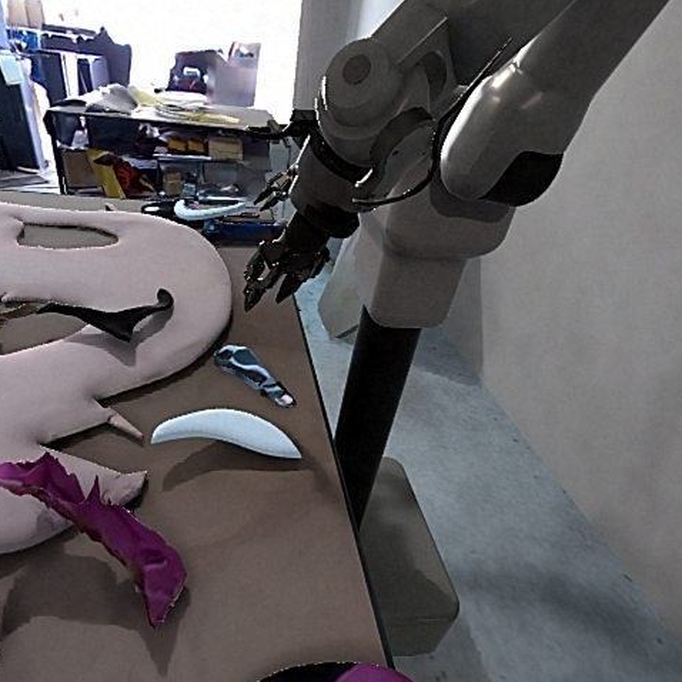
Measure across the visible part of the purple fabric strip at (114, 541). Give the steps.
Real span ~ 19.5 cm
Opposite edges: (21, 459), (176, 597)
Span in pixels = sqrt((176 - 21)**2 + (597 - 459)**2) = 208 px
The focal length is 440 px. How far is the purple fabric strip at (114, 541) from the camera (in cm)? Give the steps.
Distance from the camera = focal length * real span / span in pixels = 440 * 19.5 / 208 = 41.2 cm
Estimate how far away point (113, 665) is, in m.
0.340
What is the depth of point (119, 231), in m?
1.042
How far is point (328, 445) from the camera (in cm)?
55.8
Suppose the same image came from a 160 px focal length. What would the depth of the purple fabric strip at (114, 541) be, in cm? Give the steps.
Distance from the camera = focal length * real span / span in pixels = 160 * 19.5 / 208 = 15.0 cm
